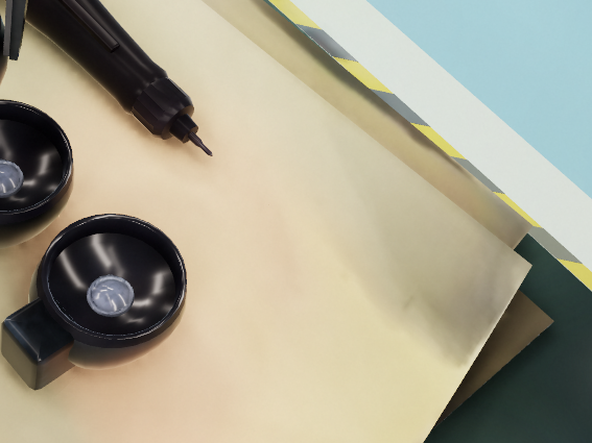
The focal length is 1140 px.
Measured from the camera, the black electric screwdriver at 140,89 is 66.9 centimeters away.
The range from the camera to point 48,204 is 59.6 centimeters.
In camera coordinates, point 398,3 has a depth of 194.9 centimeters.
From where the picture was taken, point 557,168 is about 184.6 centimeters away.
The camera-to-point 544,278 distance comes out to 73.8 centimeters.
